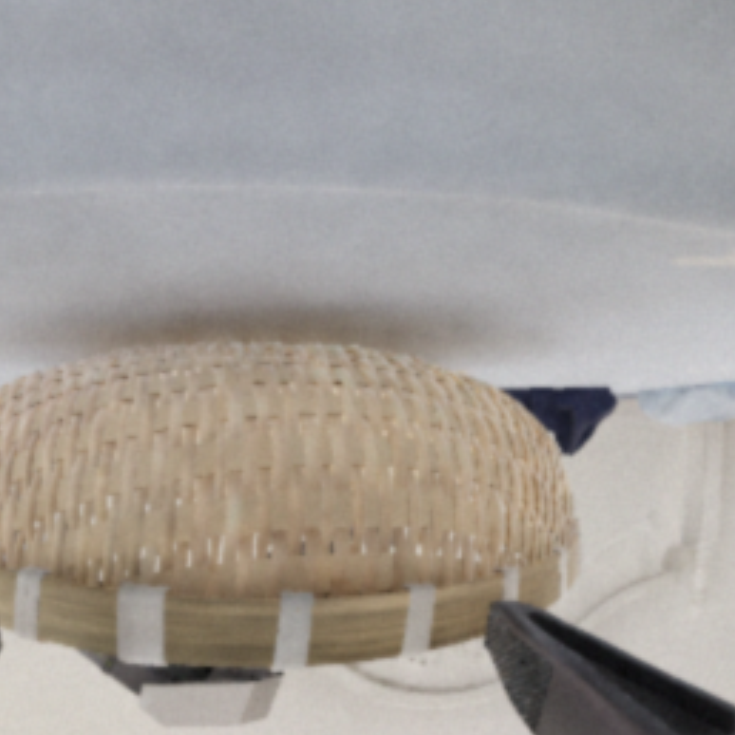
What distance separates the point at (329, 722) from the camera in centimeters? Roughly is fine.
That's 118 cm.
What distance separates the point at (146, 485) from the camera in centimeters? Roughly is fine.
That's 11 cm.
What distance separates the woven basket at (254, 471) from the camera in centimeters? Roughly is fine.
That's 12 cm.
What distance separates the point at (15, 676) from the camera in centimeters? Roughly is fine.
That's 103 cm.
